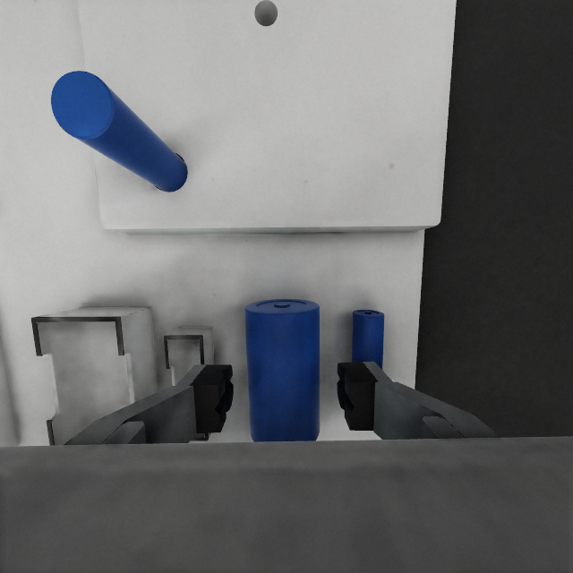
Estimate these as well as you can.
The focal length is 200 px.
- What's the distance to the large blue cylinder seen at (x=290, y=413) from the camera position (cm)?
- 7.7 centimetres, roughly.
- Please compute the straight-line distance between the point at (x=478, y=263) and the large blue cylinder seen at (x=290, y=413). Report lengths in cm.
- approx 12.4 centimetres
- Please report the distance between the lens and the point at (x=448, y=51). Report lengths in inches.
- Roughly 3.2 inches.
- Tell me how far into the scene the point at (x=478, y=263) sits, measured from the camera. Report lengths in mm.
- The point at (x=478, y=263) sits about 109 millimetres away.
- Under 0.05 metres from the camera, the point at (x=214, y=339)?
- no
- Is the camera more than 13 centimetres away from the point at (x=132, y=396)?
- no
